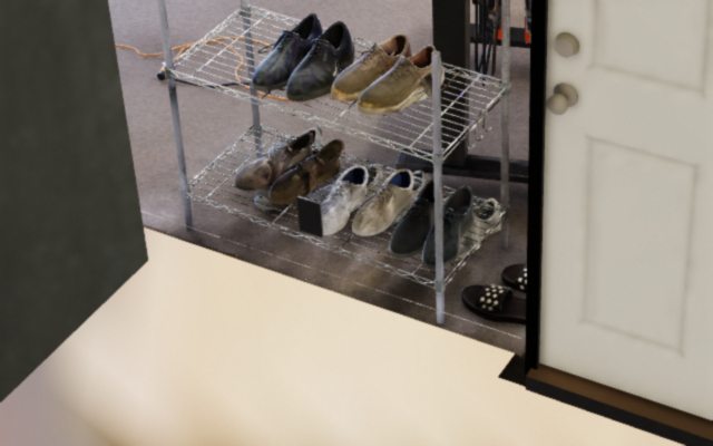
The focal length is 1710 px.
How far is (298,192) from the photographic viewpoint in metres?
5.057

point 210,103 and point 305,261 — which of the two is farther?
point 210,103

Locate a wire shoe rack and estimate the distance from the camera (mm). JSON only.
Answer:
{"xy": [169, 76], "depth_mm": 4892}

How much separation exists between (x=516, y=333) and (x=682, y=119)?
106.2cm

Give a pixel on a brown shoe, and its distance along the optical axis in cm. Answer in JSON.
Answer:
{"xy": [316, 164], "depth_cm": 506.1}

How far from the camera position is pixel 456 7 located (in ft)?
16.171

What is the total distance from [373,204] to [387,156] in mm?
591

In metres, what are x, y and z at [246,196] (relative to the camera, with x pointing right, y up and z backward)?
(-0.344, 0.082, -5.361)

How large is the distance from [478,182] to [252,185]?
741 millimetres

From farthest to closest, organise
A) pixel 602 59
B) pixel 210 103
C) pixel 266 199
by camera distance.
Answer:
pixel 210 103
pixel 266 199
pixel 602 59

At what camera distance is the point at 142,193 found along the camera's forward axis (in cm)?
540.1

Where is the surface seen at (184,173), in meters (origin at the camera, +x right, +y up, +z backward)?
(-0.514, 0.148, -5.103)

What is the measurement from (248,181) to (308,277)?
1.120ft

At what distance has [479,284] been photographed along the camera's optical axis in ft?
16.294

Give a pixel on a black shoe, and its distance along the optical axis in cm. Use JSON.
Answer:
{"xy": [311, 73], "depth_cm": 469.9}

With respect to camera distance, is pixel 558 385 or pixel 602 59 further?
pixel 558 385

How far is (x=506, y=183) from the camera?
4.942 meters

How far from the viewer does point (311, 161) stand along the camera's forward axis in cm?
507.0

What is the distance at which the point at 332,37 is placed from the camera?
4.859 m

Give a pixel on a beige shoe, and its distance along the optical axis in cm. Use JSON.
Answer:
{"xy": [380, 203], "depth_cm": 492.9}

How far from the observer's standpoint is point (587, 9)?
389.4 cm
